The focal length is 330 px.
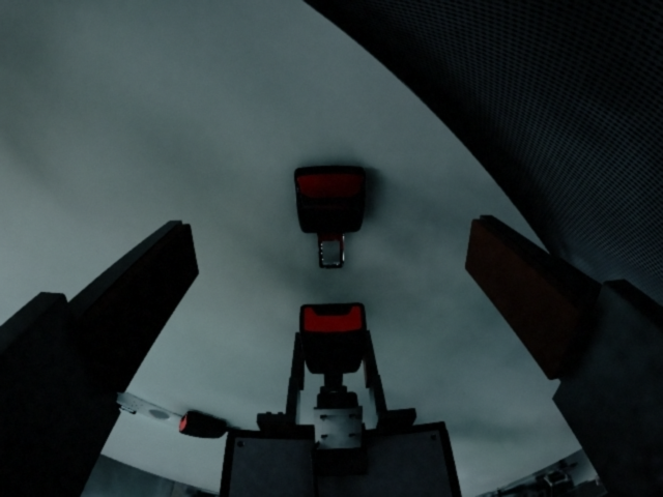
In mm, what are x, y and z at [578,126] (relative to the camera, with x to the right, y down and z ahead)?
(151, -74, 155)

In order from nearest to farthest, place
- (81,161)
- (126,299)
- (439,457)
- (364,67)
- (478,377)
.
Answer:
(126,299) → (439,457) → (364,67) → (81,161) → (478,377)

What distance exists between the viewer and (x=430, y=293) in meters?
0.321

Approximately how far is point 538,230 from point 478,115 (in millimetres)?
166

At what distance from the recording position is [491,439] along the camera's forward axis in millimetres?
649

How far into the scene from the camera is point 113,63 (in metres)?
0.175

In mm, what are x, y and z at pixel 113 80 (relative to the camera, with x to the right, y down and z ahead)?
(-158, -122, 183)

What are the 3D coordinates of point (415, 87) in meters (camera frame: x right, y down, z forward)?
(0.078, -0.149, 0.277)

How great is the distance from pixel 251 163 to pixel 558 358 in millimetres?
226

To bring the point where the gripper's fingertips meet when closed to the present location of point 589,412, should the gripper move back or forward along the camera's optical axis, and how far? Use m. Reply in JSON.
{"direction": "back", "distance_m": 0.048}

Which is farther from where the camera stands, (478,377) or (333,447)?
(478,377)

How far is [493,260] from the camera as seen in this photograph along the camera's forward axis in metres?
0.072

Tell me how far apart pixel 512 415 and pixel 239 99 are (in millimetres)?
726

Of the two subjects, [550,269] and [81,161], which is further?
[81,161]

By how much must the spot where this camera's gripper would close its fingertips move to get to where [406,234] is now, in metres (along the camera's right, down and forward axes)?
(0.063, -0.011, 0.190)

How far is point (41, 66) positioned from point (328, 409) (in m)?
0.325

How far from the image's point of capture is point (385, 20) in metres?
0.185

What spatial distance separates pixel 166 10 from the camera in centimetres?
16.0

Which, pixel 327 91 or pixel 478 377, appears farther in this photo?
pixel 478 377

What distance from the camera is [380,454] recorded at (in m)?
0.173

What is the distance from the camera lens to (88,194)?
0.236 metres

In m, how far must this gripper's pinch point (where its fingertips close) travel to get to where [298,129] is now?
0.158

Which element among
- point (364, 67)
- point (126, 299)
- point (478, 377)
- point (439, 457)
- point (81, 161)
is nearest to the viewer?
point (126, 299)

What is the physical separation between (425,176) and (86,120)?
10.69 inches

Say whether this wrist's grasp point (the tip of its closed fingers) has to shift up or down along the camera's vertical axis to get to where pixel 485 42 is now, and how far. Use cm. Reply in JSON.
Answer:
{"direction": "up", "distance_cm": 11.6}

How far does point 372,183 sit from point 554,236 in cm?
20.9

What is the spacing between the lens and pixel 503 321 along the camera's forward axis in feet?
1.176
